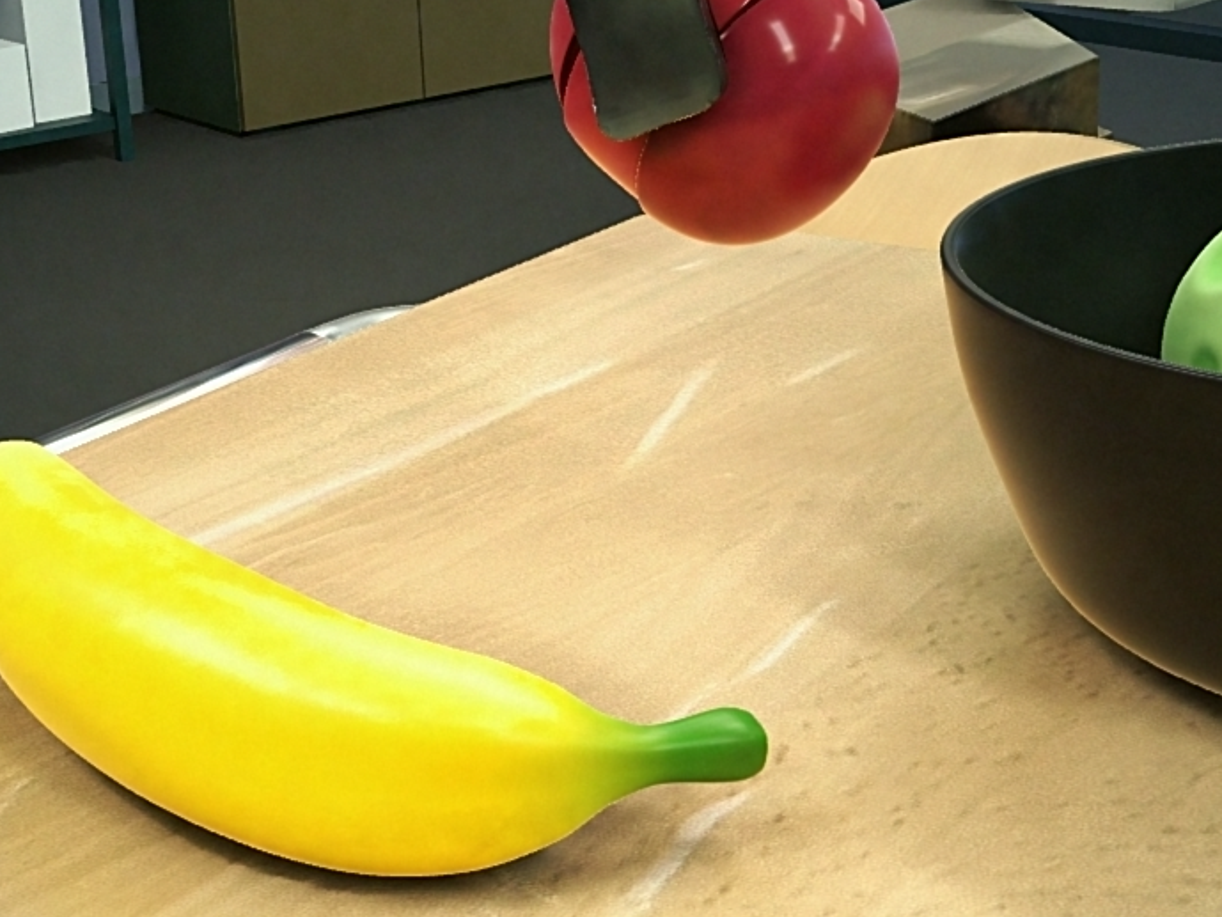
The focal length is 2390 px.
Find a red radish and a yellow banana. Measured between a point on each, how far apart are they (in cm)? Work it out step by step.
Red radish: pixel (843, 52), depth ≈ 37.4 cm
Yellow banana: pixel (149, 660), depth ≈ 34.7 cm
Offset in the image plane ≈ 13.9 cm
Depth offset = 37.4 − 34.7 = 2.7 cm
Total distance = √(offset in the image plane² + depth offset²) = √(13.9² + 2.7²) = 14.2 cm
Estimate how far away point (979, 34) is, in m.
1.449
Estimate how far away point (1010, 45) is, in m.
1.412
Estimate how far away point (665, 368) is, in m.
0.562
